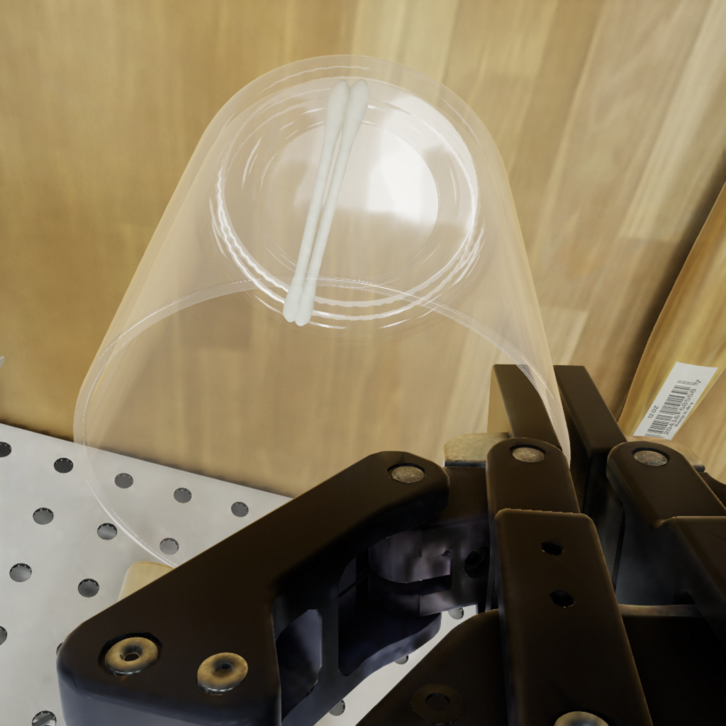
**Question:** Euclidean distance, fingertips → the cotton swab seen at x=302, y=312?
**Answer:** 3 inches

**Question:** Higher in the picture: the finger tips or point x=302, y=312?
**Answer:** point x=302, y=312

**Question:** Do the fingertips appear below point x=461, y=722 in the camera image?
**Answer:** no

